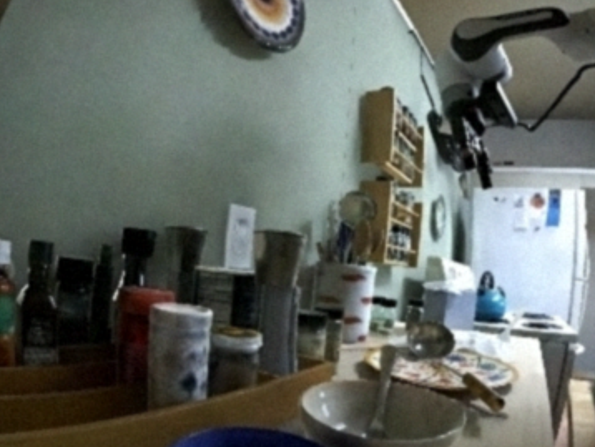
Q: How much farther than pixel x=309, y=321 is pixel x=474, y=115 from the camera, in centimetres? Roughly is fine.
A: 21
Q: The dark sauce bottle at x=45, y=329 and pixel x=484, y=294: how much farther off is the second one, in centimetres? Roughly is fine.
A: 102
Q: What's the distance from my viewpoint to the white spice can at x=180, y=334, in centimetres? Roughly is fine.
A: 26
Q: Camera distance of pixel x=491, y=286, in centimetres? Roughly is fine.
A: 140
